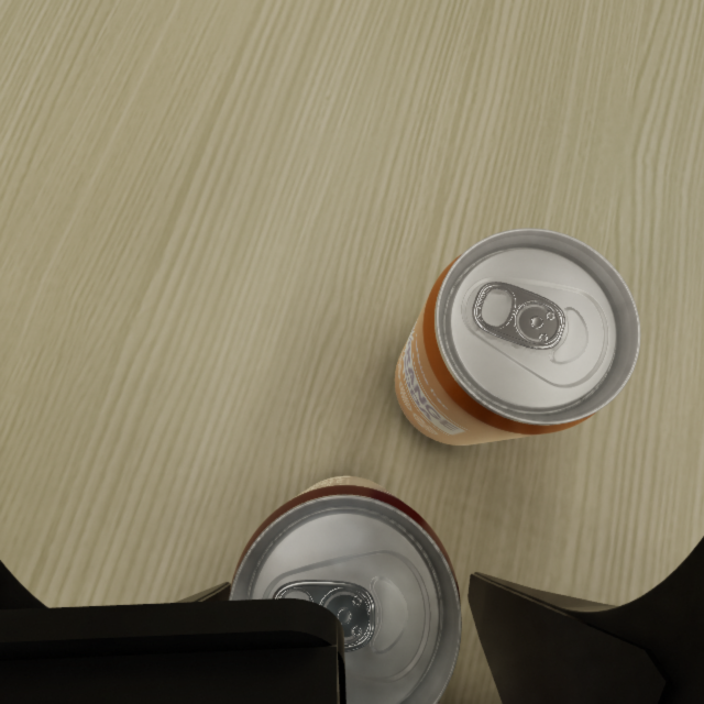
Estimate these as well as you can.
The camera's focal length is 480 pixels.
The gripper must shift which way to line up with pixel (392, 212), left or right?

right

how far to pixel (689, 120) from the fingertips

29.5 centimeters

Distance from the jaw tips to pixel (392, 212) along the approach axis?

14.6 centimeters

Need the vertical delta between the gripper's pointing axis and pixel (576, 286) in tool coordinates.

up: 9.5 centimeters

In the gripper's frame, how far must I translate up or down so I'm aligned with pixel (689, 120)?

up: 14.2 centimeters

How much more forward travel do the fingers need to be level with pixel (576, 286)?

1.5 centimeters

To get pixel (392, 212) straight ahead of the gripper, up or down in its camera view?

up

